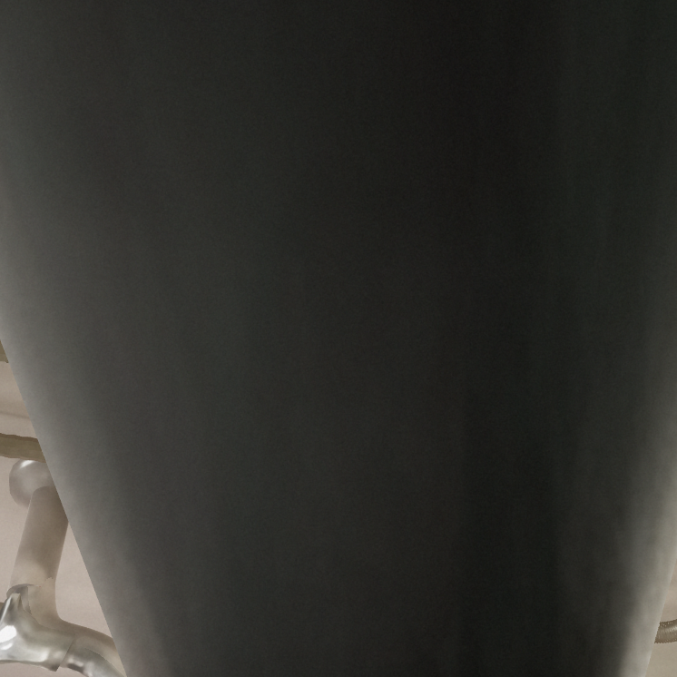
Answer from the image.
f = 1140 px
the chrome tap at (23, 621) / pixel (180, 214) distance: 0.677 metres.
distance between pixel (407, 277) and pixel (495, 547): 0.011 metres.
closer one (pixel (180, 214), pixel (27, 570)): Pixel (180, 214).
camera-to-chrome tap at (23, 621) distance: 0.659 metres.
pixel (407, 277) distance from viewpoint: 0.025 metres.
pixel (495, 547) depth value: 0.033 metres.
